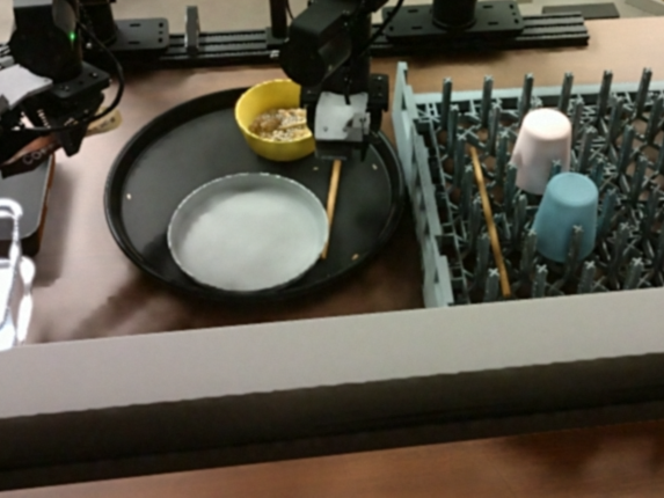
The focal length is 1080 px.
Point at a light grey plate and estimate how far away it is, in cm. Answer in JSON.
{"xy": [290, 226], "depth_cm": 129.1}
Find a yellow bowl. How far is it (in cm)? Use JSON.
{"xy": [286, 89], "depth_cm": 141.8}
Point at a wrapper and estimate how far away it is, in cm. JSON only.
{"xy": [41, 151], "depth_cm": 115.9}
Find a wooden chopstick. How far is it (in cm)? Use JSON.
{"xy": [493, 237], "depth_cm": 125.6}
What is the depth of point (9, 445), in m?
0.650
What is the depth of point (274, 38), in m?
1.515
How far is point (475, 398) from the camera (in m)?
0.691
